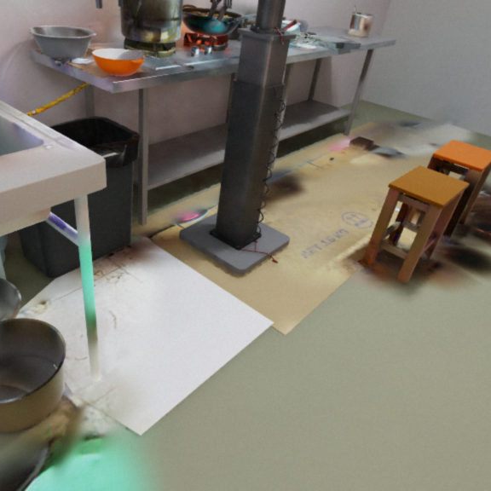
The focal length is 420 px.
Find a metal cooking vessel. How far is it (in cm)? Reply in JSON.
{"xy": [17, 371], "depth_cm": 142.9}
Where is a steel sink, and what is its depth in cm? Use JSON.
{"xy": [1, 176], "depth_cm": 89.7}
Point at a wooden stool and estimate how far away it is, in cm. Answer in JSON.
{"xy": [436, 214], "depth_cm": 181.1}
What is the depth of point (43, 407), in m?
1.260
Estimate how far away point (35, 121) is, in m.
1.170
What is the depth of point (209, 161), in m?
2.484
